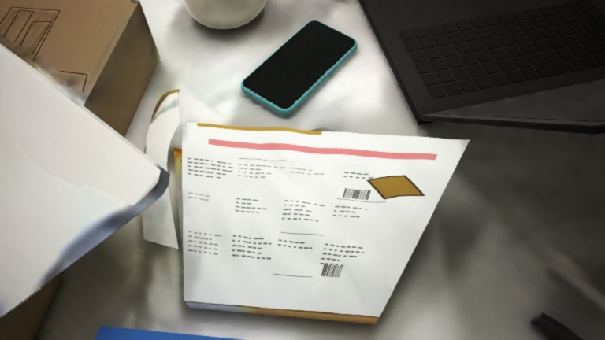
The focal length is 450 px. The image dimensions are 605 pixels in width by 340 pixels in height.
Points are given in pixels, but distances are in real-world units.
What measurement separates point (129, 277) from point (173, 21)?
1.097 ft

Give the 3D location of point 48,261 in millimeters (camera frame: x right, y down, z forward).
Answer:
(-168, 61, 300)

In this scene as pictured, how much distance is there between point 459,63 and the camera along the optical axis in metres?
0.52

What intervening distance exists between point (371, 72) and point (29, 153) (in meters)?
0.35

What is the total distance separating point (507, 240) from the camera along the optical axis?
41.3cm

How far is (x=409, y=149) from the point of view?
0.39 metres

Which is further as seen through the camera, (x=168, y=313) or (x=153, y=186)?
(x=168, y=313)

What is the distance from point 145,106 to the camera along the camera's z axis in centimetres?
50.0

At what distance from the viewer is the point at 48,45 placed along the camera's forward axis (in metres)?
0.43

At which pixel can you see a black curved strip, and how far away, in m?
(554, 330), 0.356 m

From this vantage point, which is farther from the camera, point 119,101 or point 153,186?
point 119,101

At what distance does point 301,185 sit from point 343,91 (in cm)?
16.1

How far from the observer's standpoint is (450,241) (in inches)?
16.24

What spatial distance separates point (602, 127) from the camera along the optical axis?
9.66 inches

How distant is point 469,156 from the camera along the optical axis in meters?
0.46

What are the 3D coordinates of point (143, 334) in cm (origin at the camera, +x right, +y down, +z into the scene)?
(-11.3, 11.7, 32.2)

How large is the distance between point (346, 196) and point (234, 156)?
114 millimetres

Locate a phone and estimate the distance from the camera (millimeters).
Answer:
(301, 53), 529 millimeters

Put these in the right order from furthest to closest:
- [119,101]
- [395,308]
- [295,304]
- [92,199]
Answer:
[119,101], [395,308], [295,304], [92,199]
